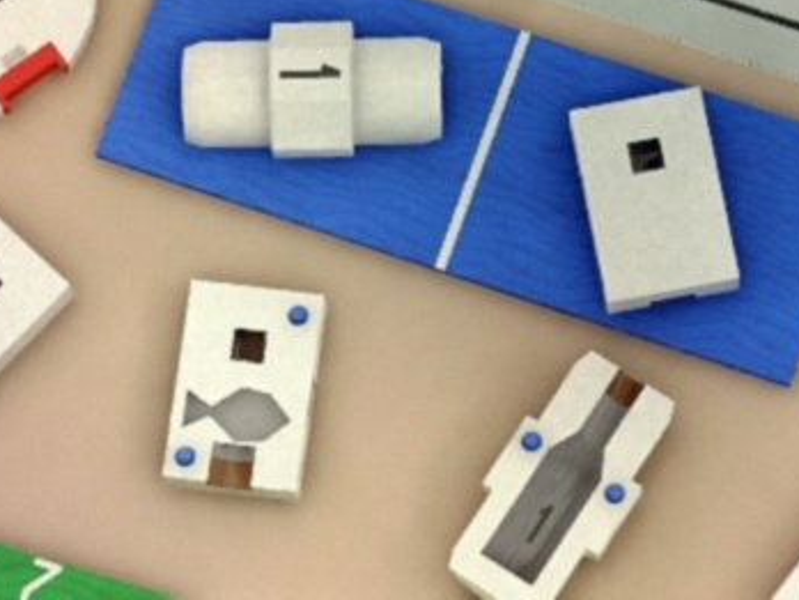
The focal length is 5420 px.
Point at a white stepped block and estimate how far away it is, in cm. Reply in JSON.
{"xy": [584, 456], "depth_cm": 264.1}
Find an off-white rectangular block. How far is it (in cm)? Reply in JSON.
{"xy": [662, 212], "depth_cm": 267.0}
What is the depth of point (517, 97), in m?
2.712
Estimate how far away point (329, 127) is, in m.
2.686
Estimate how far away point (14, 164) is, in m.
2.715
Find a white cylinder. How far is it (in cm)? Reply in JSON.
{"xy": [334, 102], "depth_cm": 267.9}
